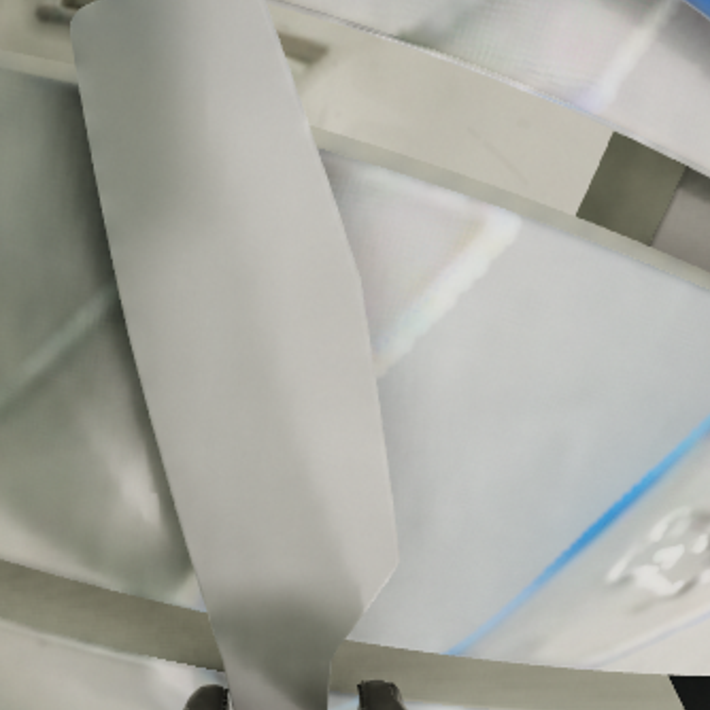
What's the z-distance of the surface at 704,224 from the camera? 0.098m
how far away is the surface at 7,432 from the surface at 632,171 0.102m
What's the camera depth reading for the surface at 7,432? 0.082m
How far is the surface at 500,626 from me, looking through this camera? 0.107m
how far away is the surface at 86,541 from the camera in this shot 0.091m
